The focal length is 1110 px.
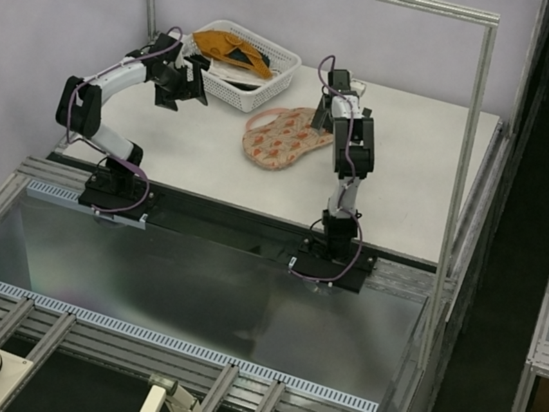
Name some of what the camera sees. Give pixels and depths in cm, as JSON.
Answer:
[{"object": "mustard yellow garment", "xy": [215, 43], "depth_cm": 335.7}, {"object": "white plastic basket", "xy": [247, 102], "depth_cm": 323.8}, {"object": "pink case", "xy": [268, 142], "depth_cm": 311.4}]

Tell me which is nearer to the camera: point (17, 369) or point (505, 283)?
point (17, 369)

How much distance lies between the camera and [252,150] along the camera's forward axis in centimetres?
308.6

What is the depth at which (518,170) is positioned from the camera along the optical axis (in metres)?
4.63

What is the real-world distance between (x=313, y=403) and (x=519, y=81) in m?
1.26

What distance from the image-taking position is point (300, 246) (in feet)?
9.31

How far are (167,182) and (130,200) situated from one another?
131 mm

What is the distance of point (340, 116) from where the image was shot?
8.378ft

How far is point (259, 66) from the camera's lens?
3.35 meters

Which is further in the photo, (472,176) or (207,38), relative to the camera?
(207,38)

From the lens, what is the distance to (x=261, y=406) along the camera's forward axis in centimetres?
243.0

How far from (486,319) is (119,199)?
161.3 centimetres

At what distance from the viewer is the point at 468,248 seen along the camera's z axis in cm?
295.8

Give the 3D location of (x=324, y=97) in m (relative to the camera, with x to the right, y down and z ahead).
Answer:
(0.123, -0.268, 2.749)

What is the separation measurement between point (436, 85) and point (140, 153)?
0.97m

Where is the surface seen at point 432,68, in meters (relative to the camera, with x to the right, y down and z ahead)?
(0.475, -0.412, 3.327)

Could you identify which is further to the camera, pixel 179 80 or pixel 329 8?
pixel 329 8

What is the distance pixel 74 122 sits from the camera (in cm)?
265.7
